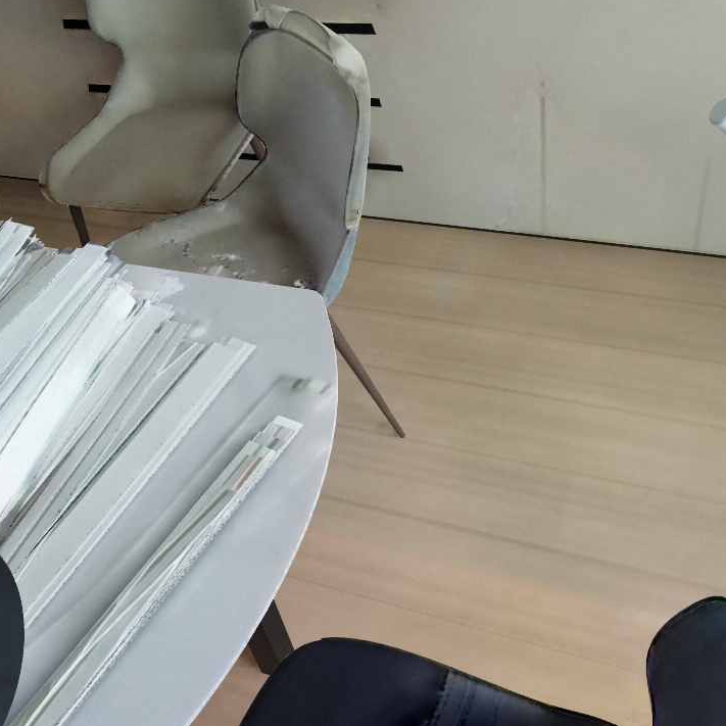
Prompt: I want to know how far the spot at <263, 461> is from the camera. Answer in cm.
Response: 88.5

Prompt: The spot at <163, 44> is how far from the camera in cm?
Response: 213.0

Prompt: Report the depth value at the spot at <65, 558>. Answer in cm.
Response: 83.6

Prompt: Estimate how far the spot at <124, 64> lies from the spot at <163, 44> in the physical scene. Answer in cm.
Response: 13.1

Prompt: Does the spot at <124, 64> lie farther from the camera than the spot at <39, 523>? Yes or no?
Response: yes

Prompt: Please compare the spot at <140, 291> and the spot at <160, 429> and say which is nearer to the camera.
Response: spot at <160, 429>

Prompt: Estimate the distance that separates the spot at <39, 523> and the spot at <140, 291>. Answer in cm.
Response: 35.6

